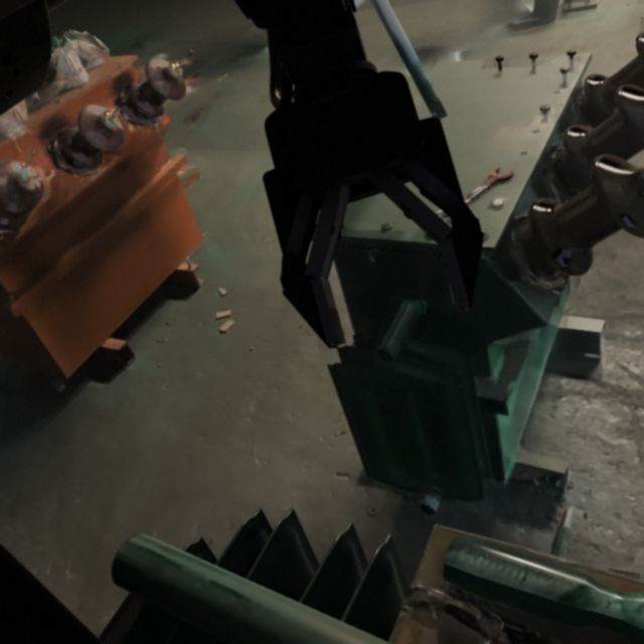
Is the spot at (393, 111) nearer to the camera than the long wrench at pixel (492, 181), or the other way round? spot at (393, 111)
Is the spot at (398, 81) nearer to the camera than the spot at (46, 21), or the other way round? spot at (398, 81)
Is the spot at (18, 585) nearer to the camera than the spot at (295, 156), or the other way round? spot at (295, 156)
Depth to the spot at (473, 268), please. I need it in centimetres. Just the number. 33.9
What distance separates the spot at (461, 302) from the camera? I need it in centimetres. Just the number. 33.9
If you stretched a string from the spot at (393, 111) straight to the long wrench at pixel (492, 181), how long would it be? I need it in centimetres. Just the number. 83.3
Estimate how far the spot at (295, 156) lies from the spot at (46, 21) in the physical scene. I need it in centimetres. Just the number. 26.0
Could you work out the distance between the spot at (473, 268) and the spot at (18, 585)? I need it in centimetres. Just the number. 71.6
